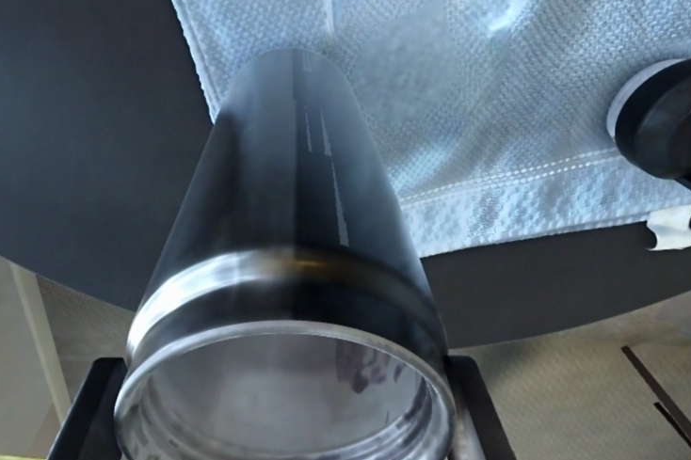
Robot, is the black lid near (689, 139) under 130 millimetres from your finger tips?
no
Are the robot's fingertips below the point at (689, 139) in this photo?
yes
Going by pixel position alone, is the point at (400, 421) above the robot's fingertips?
no
